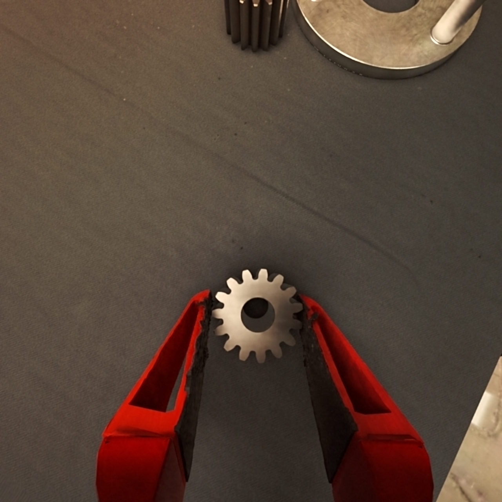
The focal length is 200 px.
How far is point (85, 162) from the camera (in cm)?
13.0
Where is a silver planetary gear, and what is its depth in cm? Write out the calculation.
Position in the image: (242, 326)
Edges: (256, 357), (258, 269)
Span in the image = sqrt((258 - 256)^2 + (357 - 269)^2) = 88 px
True span: about 4.0 cm
Distance = focal length * true span / span in the image = 200 * 4.0 / 88 = 9.1 cm
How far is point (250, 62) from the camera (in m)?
0.14
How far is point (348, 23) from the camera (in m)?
0.14
